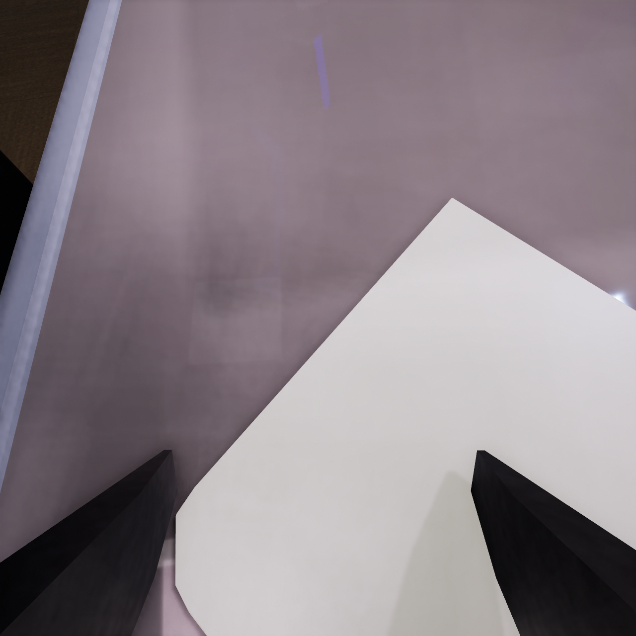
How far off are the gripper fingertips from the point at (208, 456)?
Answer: ~2.7 centimetres
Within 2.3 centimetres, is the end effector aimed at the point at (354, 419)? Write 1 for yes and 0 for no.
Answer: 1
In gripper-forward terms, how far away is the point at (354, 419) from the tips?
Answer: ~1.1 centimetres
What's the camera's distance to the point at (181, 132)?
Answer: ~13.6 centimetres
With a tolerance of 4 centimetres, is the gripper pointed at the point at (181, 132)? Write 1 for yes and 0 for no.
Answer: 0
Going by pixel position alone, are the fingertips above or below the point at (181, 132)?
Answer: below
